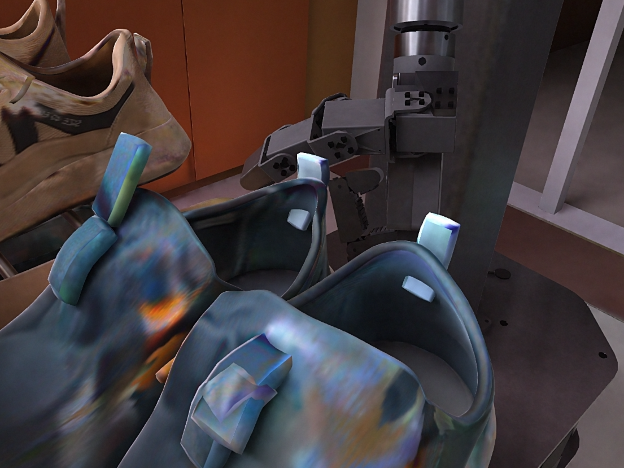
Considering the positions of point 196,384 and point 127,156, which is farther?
point 127,156

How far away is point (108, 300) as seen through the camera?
0.616 feet

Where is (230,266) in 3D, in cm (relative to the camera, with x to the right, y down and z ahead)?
(-4.5, 1.8, 31.2)

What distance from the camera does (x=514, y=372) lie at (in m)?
0.791

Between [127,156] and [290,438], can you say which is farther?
[127,156]

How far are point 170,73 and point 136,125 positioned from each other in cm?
141.8

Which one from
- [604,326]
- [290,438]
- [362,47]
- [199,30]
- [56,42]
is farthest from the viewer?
[362,47]

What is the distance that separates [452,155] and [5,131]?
1.422 ft

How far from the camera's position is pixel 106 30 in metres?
1.543

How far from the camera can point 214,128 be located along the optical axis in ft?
6.357

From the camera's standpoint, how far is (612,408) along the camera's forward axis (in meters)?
1.274

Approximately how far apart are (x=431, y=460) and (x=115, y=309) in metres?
0.109

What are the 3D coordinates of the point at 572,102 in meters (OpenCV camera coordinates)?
(0.815, -0.411, 1.780)

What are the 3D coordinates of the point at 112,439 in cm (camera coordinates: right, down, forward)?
(-6.3, 6.5, 17.9)

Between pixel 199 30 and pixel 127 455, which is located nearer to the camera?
pixel 127 455

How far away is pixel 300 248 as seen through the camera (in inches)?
12.06

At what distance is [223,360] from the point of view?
147 millimetres

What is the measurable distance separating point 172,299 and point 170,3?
1.640m

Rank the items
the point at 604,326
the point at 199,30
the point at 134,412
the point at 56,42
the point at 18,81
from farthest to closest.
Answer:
1. the point at 199,30
2. the point at 604,326
3. the point at 56,42
4. the point at 18,81
5. the point at 134,412

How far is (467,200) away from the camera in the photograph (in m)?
0.652

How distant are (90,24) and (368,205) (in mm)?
1132

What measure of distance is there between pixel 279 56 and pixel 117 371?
6.355 ft

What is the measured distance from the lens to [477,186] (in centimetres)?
65.3
